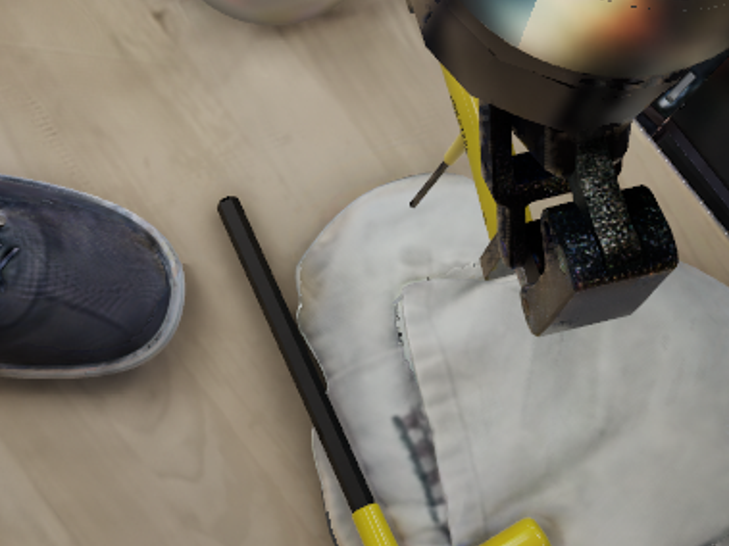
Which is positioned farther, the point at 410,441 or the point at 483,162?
the point at 410,441

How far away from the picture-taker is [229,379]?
0.892m

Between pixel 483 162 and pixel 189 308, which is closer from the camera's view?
pixel 483 162

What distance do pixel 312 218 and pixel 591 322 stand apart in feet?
1.305

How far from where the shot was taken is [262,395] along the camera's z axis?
0.891 metres

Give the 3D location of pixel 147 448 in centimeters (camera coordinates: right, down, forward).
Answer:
(-9.5, 7.7, 88.2)

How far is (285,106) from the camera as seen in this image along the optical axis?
36.26 inches

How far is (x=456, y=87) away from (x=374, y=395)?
12.19 inches

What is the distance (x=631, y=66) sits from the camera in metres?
0.403

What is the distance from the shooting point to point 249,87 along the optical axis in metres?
0.922

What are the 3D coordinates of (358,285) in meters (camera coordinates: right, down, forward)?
(-0.003, 0.005, 0.882)

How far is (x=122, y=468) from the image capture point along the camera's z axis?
87.9 cm

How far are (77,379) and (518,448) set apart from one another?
195mm

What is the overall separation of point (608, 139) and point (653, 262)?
0.103ft

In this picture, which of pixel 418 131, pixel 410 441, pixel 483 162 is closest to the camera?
pixel 483 162

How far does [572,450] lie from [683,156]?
35.63 inches

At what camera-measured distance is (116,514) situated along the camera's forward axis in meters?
0.875

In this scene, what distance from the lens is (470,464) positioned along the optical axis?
2.828 feet

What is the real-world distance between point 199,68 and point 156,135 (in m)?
0.038

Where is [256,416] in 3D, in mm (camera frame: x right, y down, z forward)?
(-48, 63, 889)

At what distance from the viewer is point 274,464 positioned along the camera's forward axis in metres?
0.885

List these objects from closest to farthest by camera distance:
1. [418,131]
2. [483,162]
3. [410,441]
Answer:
1. [483,162]
2. [410,441]
3. [418,131]
